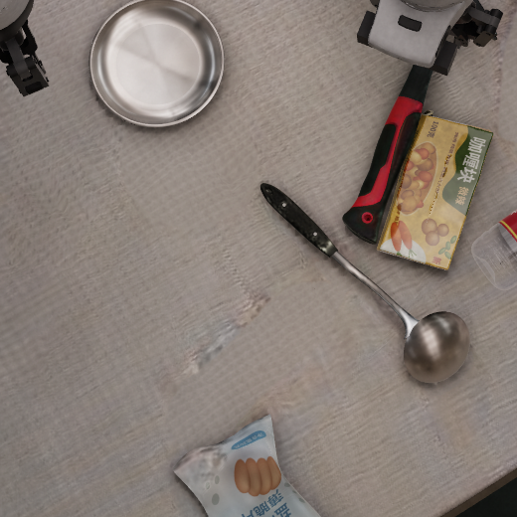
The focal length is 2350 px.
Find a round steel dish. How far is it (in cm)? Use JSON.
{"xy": [145, 72], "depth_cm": 241.3}
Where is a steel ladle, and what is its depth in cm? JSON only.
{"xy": [442, 335], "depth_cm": 230.6}
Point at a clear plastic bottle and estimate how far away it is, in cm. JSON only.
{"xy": [514, 252], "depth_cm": 230.2}
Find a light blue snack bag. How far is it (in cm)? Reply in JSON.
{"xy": [246, 513], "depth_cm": 229.5}
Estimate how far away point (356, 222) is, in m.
2.350
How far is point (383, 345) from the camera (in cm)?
234.7
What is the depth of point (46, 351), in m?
2.356
